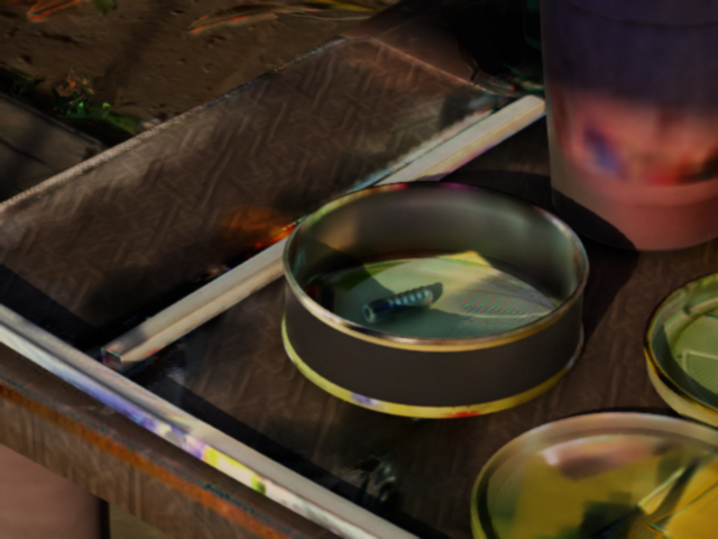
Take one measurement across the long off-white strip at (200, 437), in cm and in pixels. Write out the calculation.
Real size ≈ 1.4 cm
Endpoints: (191, 454), (208, 424)
Size in pixels = sqrt((208 - 191)^2 + (454 - 424)^2) = 34 px
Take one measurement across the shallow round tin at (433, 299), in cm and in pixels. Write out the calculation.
Real size ≈ 12.4 cm
Endpoints: (286, 297), (582, 302)
Size in pixels = sqrt((582 - 286)^2 + (302 - 297)^2) = 296 px
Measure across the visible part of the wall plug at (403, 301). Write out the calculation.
Real size ≈ 3.2 cm
Endpoints: (363, 314), (431, 293)
Size in pixels = sqrt((431 - 363)^2 + (314 - 293)^2) = 71 px
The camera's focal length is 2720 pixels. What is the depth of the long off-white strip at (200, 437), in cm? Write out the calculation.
Depth = focal length * real size / size in pixels = 2720 * 1.4 / 34 = 112.0 cm
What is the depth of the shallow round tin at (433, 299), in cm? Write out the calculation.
Depth = focal length * real size / size in pixels = 2720 * 12.4 / 296 = 113.9 cm
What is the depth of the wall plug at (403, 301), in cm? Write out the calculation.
Depth = focal length * real size / size in pixels = 2720 * 3.2 / 71 = 122.6 cm
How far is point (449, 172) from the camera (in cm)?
129.8
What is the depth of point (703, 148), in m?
1.21
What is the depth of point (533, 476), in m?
1.08
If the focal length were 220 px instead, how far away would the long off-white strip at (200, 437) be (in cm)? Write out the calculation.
Depth = focal length * real size / size in pixels = 220 * 1.4 / 34 = 9.1 cm
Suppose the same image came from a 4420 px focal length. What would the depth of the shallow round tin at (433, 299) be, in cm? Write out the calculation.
Depth = focal length * real size / size in pixels = 4420 * 12.4 / 296 = 185.2 cm
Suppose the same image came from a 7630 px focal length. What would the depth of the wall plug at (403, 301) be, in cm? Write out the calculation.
Depth = focal length * real size / size in pixels = 7630 * 3.2 / 71 = 343.9 cm
